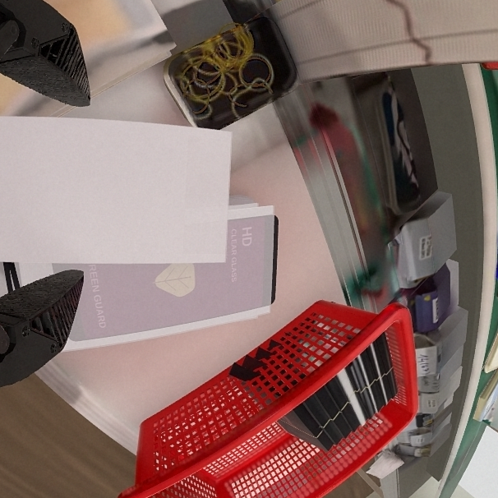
In its own frame, the gripper should go toward the red basket seen at (325, 482) by 0.21 metres right and 0.36 metres down.
In its own frame, the gripper should go toward the black tray seen at (268, 33) by 0.11 metres right and 0.12 metres up.
In its own frame, the gripper should go toward the point at (272, 97) by 0.12 metres right and 0.07 metres up.
In its own frame, the gripper should go toward the point at (347, 327) by 0.19 metres right and 0.13 metres down.
